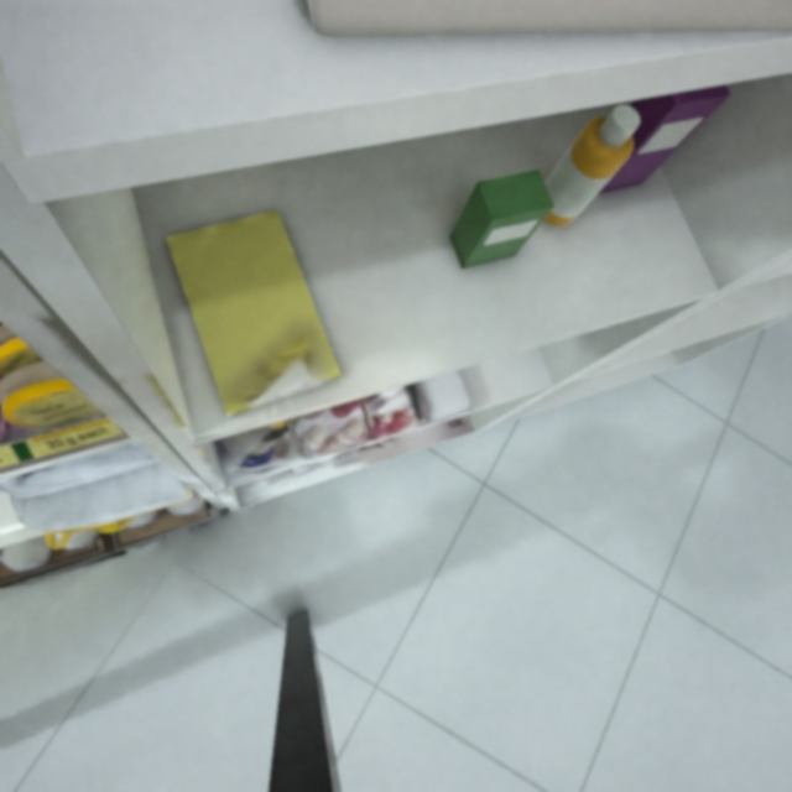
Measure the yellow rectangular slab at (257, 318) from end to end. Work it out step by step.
Actual size ≈ 18.2 cm
Edges: (224, 222), (284, 397)
Apparent size = sqrt((284 - 224)^2 + (397 - 222)^2) = 185 px
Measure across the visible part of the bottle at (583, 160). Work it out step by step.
Actual size ≈ 5.0 cm
Edges: (568, 148), (608, 181)
Apparent size = sqrt((608 - 568)^2 + (181 - 148)^2) = 52 px
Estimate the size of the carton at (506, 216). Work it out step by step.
Actual size ≈ 10.5 cm
Edges: (453, 229), (554, 205)
Apparent size = sqrt((554 - 453)^2 + (229 - 205)^2) = 104 px
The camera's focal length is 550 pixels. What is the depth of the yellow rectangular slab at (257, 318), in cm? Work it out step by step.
Distance from the camera = focal length * actual size / apparent size = 550 * 18.2 / 185 = 54.1 cm
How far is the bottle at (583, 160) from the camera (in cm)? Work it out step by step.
Distance from the camera = focal length * actual size / apparent size = 550 * 5.0 / 52 = 52.9 cm
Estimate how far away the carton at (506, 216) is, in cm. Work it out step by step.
Distance from the camera = focal length * actual size / apparent size = 550 * 10.5 / 104 = 55.5 cm
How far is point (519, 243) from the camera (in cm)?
55.5
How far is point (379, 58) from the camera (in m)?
0.170
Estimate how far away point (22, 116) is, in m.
0.145
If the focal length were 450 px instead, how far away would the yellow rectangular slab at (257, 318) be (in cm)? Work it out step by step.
Distance from the camera = focal length * actual size / apparent size = 450 * 18.2 / 185 = 44.3 cm
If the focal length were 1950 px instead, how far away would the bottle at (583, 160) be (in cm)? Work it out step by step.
Distance from the camera = focal length * actual size / apparent size = 1950 * 5.0 / 52 = 187.5 cm
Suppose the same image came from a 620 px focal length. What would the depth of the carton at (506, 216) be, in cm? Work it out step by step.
Distance from the camera = focal length * actual size / apparent size = 620 * 10.5 / 104 = 62.6 cm
